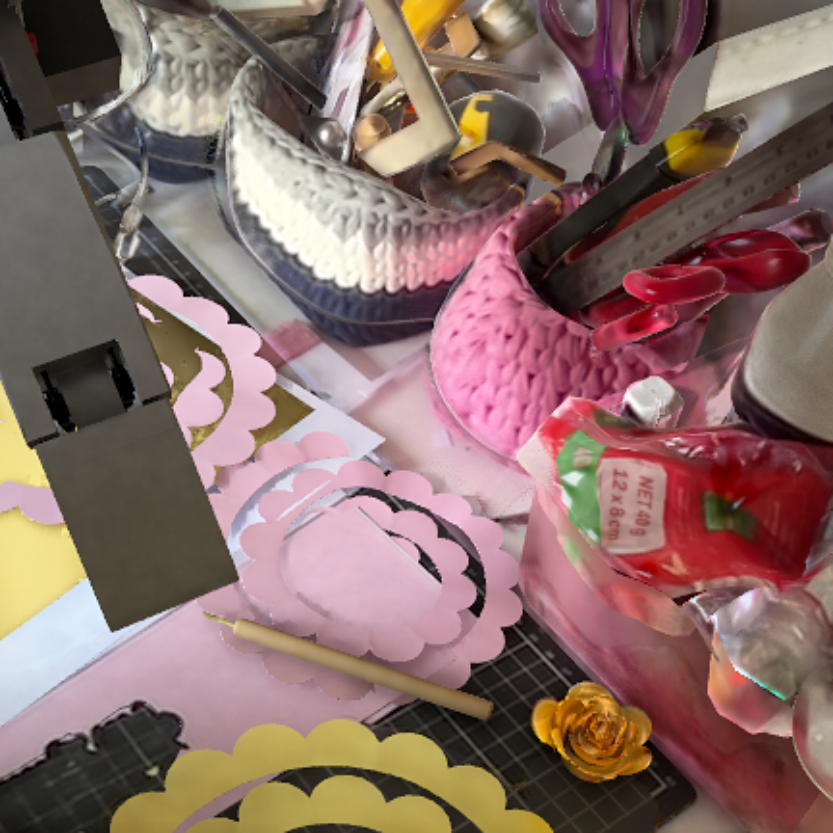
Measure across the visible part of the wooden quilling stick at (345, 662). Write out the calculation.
Real span ≈ 11.6 cm
Endpoints: (202, 614), (491, 712)
Apparent span = √((491 - 202)² + (712 - 614)²) = 305 px
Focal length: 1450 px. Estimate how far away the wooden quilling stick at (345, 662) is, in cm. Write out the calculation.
Depth = focal length · real span / apparent span = 1450 · 11.6 / 305 = 55.1 cm
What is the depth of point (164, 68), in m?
0.721
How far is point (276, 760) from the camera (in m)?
0.516
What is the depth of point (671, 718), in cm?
55.8
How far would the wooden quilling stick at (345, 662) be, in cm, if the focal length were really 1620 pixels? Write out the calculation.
Depth = focal length · real span / apparent span = 1620 · 11.6 / 305 = 61.6 cm
